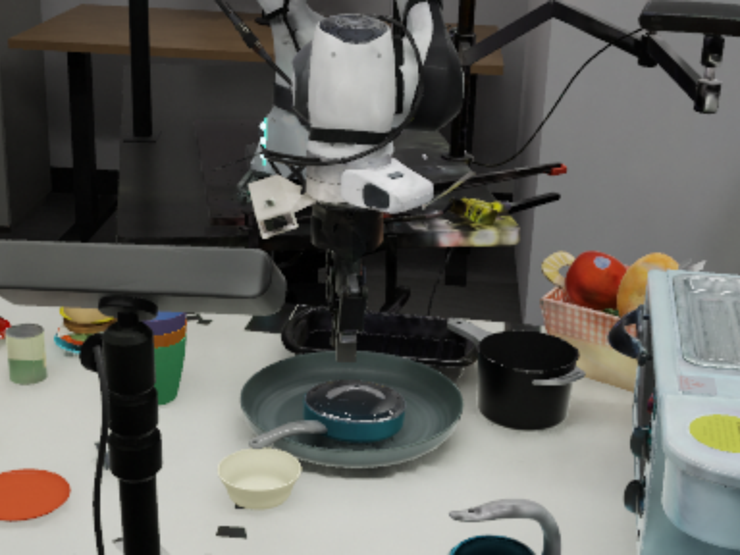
How far is the blue pan @ (x=343, y=430) located from the black pot @ (x=509, y=397)?

Roughly 0.6 feet.

How far is the pale yellow bowl @ (x=266, y=471) located from the red plate @ (x=6, y=498)?

Roughly 0.8 feet.

Estimate how far from the lens the red plate @ (x=6, y=498) is.

Roughly 3.9 feet.

Checking: how far is the black pot @ (x=509, y=397) from my camera right now?

Roughly 4.5 feet.

